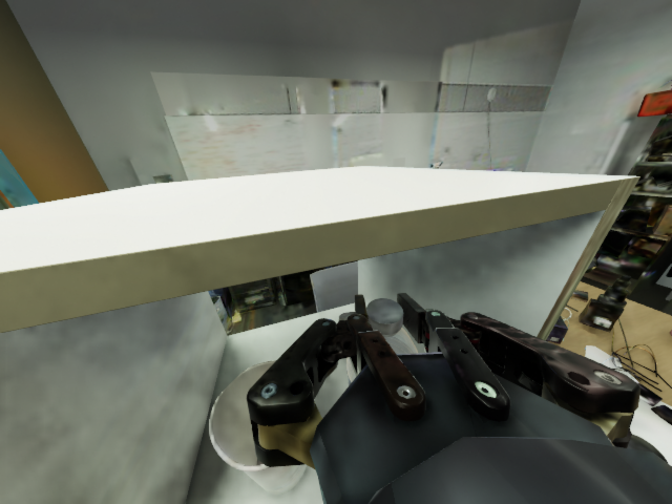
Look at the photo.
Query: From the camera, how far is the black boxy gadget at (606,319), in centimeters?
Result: 103.3
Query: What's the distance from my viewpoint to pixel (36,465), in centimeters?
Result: 10.4
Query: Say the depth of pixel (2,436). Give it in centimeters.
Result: 9.5
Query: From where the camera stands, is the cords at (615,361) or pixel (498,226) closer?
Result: pixel (498,226)
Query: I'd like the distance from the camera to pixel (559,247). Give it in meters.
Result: 0.104
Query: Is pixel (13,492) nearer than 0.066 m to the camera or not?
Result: No.
